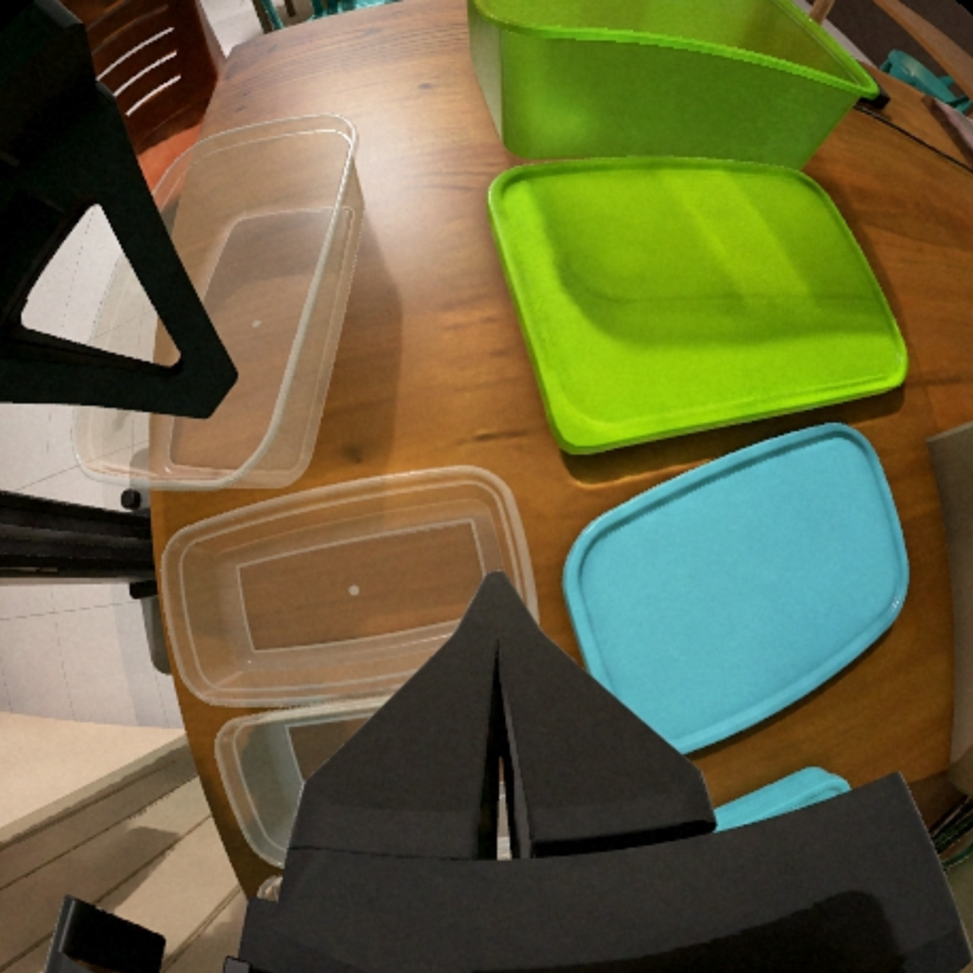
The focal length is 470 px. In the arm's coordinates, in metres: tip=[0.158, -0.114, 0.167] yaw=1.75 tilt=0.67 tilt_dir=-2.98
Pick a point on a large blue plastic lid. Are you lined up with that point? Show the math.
Large blue plastic lid: at (657, 612)
Spot straight below the gripper: (493, 579)
Gap right in the image ≈ 0.068 m
Gap up in the image ≈ -0.018 m
Image right, in the arm's axes = (cos(yaw), sin(yaw)) = (cos(1.75), sin(1.75)) = (-0.178, 0.984)
Image up, in the arm's axes = (-sin(yaw), cos(yaw)) = (-0.984, -0.178)
Move = gap right × image right + gap up × image up = 0.068 × (-0.178, 0.984) + (-0.018) × (-0.984, -0.178) = (0.006, 0.070) m
New position = tip + move = (0.158, -0.114) + (0.006, 0.070) = (0.164, -0.044) m
Distance to move = √(0.006² + 0.070²) = 0.070 m
Lined up (within 0.02 m)? 0.070 ≥ 0.02, so no
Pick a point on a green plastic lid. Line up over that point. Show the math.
Green plastic lid: at (763, 289)
Spot straight below the gripper: (493, 579)
Gap right in the image ≈ 0.145 m
Gap up in the image ≈ 0.137 m
Image right, in the arm's axes = (cos(yaw), sin(yaw)) = (cos(1.75), sin(1.75)) = (-0.178, 0.984)
Image up, in the arm's axes = (-sin(yaw), cos(yaw)) = (-0.984, -0.178)
Move = gap right × image right + gap up × image up = 0.145 × (-0.178, 0.984) + 0.137 × (-0.984, -0.178) = (-0.161, 0.118) m
New position = tip + move = (0.158, -0.114) + (-0.161, 0.118) = (-0.003, 0.004) m
Distance to move = √((-0.161)² + 0.118²) = 0.200 m
Lined up already (within 0.02 m)? 0.200 ≥ 0.02, so no
